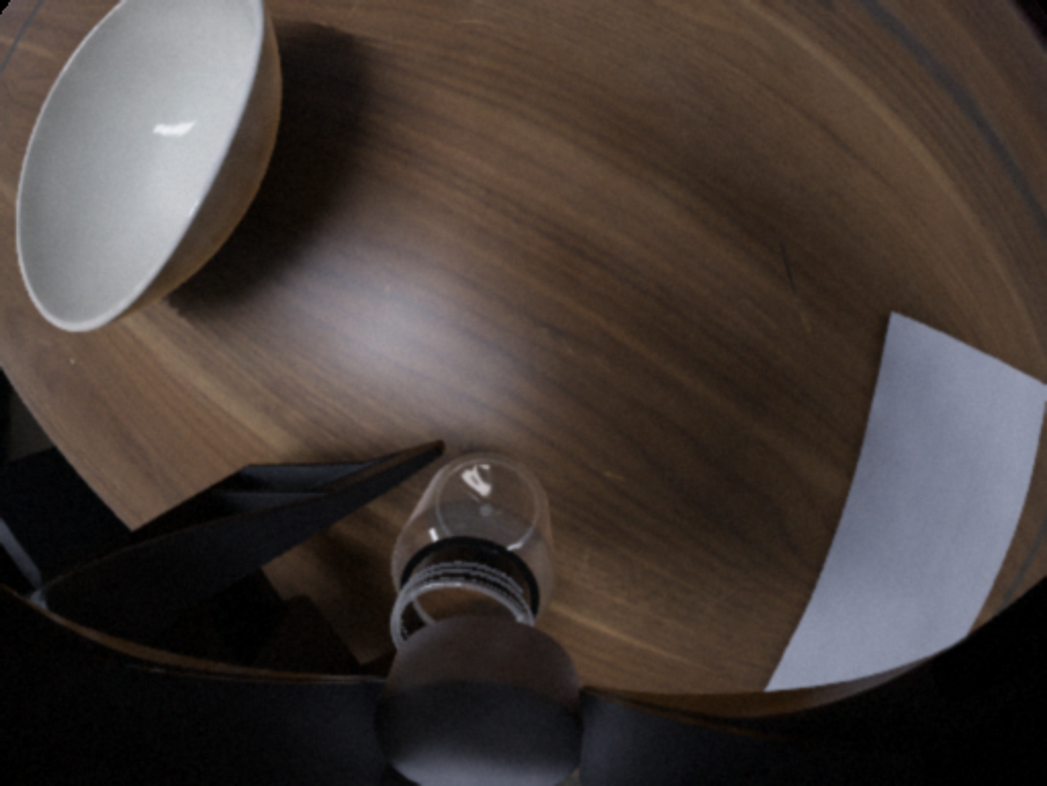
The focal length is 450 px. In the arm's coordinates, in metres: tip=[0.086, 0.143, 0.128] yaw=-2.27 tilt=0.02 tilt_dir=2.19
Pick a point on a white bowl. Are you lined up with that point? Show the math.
White bowl: at (115, 228)
Where the gripper would land: (501, 513)
Offset right in the image ≈ -0.173 m
Offset up in the image ≈ 0.122 m
Image right, in the arm's axes = (cos(yaw), sin(yaw)) = (cos(-2.27), sin(-2.27)) = (-0.644, -0.765)
Image up, in the arm's axes = (-sin(yaw), cos(yaw)) = (0.765, -0.644)
Move = offset right × image right + offset up × image up = -0.173 × (-0.644, -0.765) + 0.122 × (0.765, -0.644) = (0.205, 0.054) m
New position = tip + move = (0.086, 0.143) + (0.205, 0.054) = (0.291, 0.197) m
Distance to move = √(0.205² + 0.054²) = 0.212 m
Lined up (within 0.02 m)? 0.212 ≥ 0.02, so no
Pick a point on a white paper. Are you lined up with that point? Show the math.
White paper: at (896, 547)
Where the gripper would land: (501, 513)
Offset right in the image ≈ 0.210 m
Offset up in the image ≈ -0.038 m
Image right, in the arm's axes = (cos(yaw), sin(yaw)) = (cos(-2.27), sin(-2.27)) = (-0.644, -0.765)
Image up, in the arm's axes = (-sin(yaw), cos(yaw)) = (0.765, -0.644)
Move = offset right × image right + offset up × image up = 0.210 × (-0.644, -0.765) + (-0.038) × (0.765, -0.644) = (-0.164, -0.136) m
New position = tip + move = (0.086, 0.143) + (-0.164, -0.136) = (-0.078, 0.007) m
Distance to move = √((-0.164)² + (-0.136)²) = 0.213 m
Lined up (within 0.02 m)? 0.213 ≥ 0.02, so no
